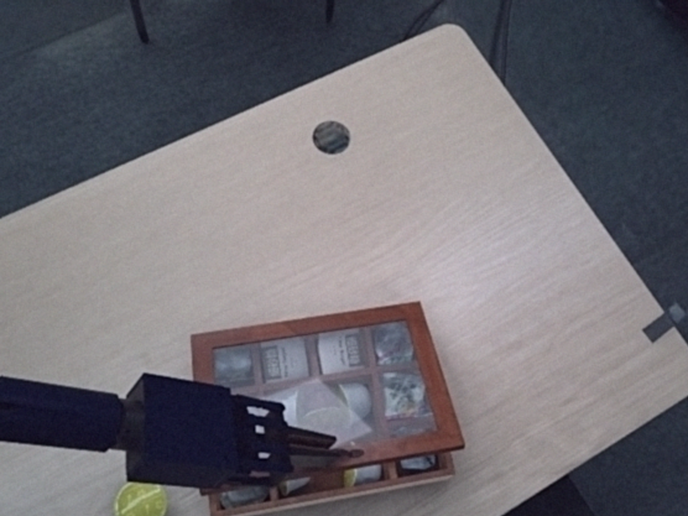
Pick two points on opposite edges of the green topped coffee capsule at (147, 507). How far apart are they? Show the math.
True size ≈ 5.4 cm
Opposite edges: (113, 507), (167, 507)
Size in pixels = 167 - 113 = 54 px
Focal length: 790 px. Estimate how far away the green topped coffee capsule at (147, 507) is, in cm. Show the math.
Distance from the camera = focal length × true size / size in pixels = 790 × 5.4 / 54 = 79.0 cm
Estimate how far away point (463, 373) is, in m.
0.94
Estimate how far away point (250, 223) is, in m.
0.98
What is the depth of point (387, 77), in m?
1.07
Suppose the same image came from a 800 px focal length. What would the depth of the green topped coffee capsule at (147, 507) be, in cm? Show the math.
Distance from the camera = focal length × true size / size in pixels = 800 × 5.4 / 54 = 80.0 cm
